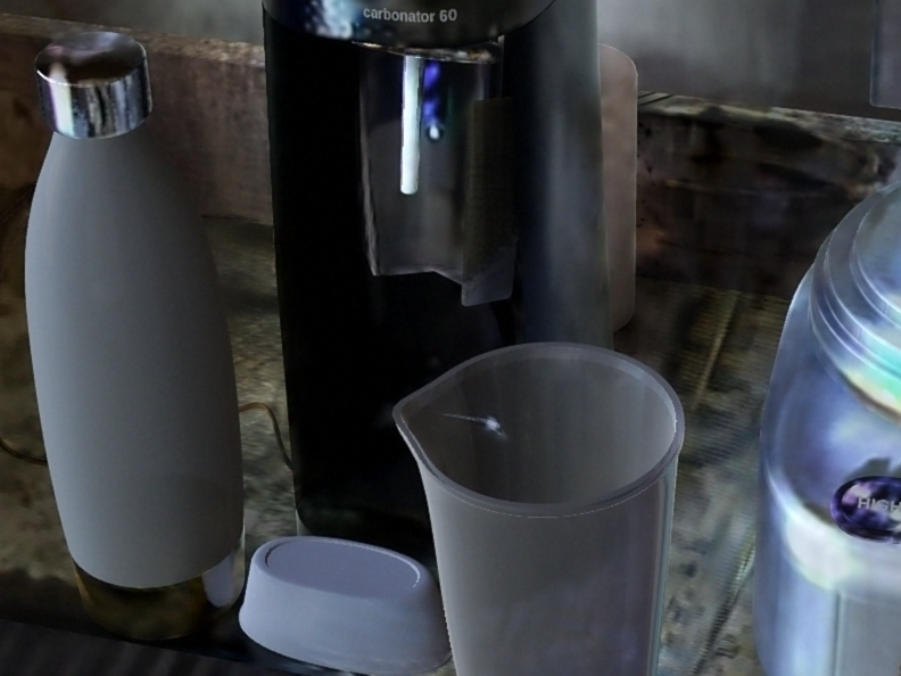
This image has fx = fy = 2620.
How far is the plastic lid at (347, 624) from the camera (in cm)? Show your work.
Physical size ≈ 5.5 cm
Edges: (339, 669), (364, 544)
Size in the image = √((364 − 339)² + (669 − 544)²) = 127 px
Depth = focal length × physical size / size in the image = 2620 × 5.5 / 127 = 113.5 cm
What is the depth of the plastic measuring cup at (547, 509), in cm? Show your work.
Physical size ≈ 9.1 cm
Edges: (429, 509), (673, 509)
Size in the image = 673 − 429 = 244 px
Depth = focal length × physical size / size in the image = 2620 × 9.1 / 244 = 97.7 cm
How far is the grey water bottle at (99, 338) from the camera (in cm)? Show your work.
Physical size ≈ 8.2 cm
Edges: (30, 348), (227, 321)
Size in the image = √((227 − 30)² + (348 − 321)²) = 199 px
Depth = focal length × physical size / size in the image = 2620 × 8.2 / 199 = 108.0 cm
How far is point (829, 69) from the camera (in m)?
1.301
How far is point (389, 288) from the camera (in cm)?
118.0
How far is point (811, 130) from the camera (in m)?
1.302
